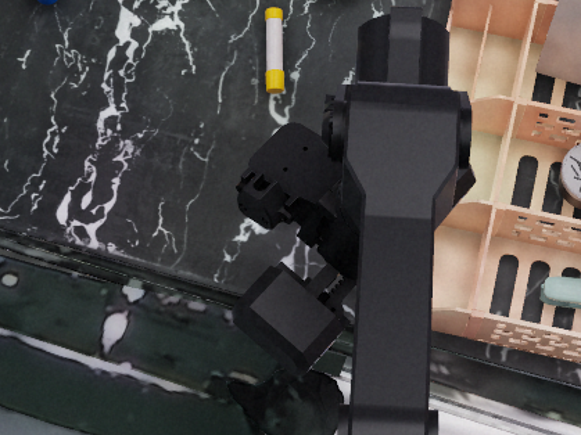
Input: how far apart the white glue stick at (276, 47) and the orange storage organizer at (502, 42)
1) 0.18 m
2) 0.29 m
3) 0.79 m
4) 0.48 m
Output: 1
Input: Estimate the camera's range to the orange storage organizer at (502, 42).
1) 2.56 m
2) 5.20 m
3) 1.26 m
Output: 3
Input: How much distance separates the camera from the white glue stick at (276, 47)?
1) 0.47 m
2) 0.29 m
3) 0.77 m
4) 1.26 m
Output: 4
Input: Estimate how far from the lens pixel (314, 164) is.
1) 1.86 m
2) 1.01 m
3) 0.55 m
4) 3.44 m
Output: 2
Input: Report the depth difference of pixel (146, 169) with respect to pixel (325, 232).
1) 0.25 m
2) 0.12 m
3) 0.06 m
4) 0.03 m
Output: 1
